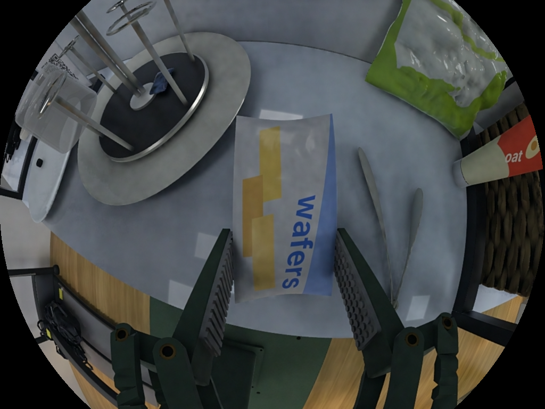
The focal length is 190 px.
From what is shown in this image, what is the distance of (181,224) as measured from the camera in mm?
174

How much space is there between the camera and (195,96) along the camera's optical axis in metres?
0.168

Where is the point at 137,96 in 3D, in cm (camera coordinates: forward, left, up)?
(16.2, 16.5, 13.2)

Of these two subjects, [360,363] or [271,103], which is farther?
[360,363]

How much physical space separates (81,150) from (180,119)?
0.182 metres

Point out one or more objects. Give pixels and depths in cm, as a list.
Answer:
- small blue packet (158, 88): 16.4 cm
- metal cup rack (134, 119): 16.7 cm
- wafer snack packet (266, 172): 10.1 cm

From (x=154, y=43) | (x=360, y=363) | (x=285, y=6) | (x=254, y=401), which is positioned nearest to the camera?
(x=285, y=6)

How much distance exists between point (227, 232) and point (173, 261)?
0.106 metres

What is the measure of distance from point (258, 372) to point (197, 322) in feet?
1.801

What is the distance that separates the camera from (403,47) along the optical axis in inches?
4.76

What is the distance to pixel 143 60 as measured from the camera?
0.191 metres

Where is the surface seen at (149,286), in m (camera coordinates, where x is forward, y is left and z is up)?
(0.164, 0.136, -0.091)

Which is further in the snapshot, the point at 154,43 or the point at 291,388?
the point at 291,388

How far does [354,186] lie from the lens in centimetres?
17.7

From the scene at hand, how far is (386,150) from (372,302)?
0.601ft

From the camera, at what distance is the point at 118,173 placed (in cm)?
16.4

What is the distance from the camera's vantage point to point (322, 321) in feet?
0.519

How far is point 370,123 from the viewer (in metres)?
0.188
